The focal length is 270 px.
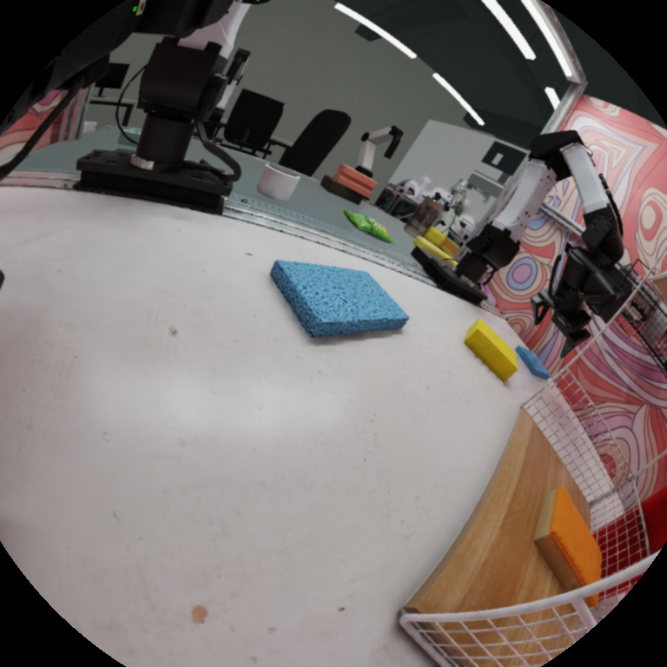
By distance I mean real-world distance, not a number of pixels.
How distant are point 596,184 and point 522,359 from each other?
15.05 inches

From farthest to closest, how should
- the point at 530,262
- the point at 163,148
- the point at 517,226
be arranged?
1. the point at 530,262
2. the point at 517,226
3. the point at 163,148

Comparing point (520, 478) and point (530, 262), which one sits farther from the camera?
point (530, 262)

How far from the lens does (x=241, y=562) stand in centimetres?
7.1

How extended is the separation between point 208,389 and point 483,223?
96.9cm

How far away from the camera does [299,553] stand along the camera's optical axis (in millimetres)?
83

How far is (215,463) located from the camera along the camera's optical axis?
3.80 inches

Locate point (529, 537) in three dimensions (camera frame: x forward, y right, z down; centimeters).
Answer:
(11.8, 14.0, 14.6)

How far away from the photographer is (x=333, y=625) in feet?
0.202

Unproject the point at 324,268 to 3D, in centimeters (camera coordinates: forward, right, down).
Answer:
(24.4, -0.8, -6.0)

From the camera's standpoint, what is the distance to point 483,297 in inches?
22.77

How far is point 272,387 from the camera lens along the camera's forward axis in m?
0.141

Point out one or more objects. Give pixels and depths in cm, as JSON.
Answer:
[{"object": "blue cleaning sponge", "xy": [326, 293], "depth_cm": 21.2}, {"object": "green snack bag", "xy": [359, 222], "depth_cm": 47.0}, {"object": "orange sponge", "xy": [562, 534], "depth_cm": 10.4}, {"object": "white cup", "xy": [280, 190], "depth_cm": 38.4}, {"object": "yellow cleaning sponge", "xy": [481, 343], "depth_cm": 32.4}, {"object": "brownish cylindrical container", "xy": [428, 207], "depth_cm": 75.5}]

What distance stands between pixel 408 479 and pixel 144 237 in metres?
0.258

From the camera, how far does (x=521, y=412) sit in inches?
10.10

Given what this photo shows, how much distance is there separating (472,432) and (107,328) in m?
0.271

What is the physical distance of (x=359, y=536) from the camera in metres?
0.100

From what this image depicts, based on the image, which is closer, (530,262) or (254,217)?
(254,217)
